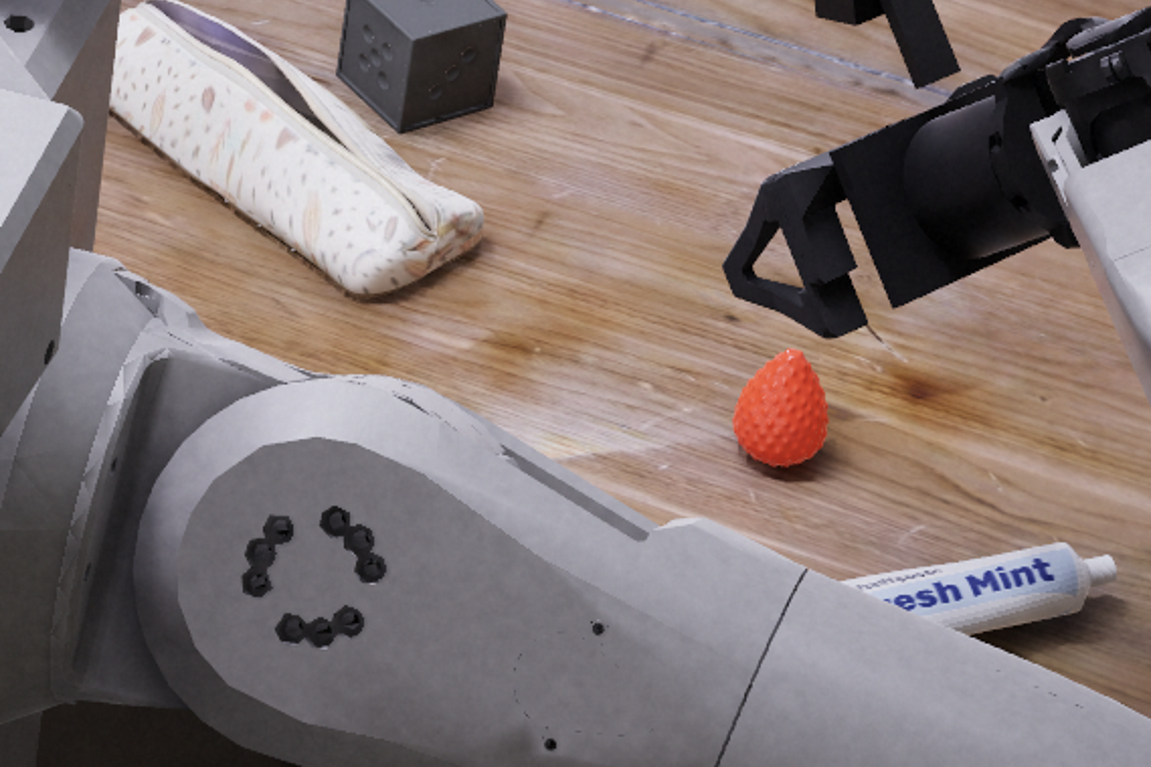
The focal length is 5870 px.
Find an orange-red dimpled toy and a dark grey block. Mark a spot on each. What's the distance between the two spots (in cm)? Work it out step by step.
Orange-red dimpled toy: at (787, 403), depth ≈ 251.3 cm
Dark grey block: at (439, 23), depth ≈ 268.9 cm
Offset in the image plane ≈ 22.7 cm
Depth offset = 268.9 - 251.3 = 17.6 cm
Total distance = sqrt(offset in the image plane^2 + depth offset^2) = sqrt(22.7^2 + 17.6^2) = 28.7 cm
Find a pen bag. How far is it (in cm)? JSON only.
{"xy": [310, 191], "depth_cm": 260.6}
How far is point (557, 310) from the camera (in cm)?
260.6
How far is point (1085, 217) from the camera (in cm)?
211.3
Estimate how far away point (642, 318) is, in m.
2.611
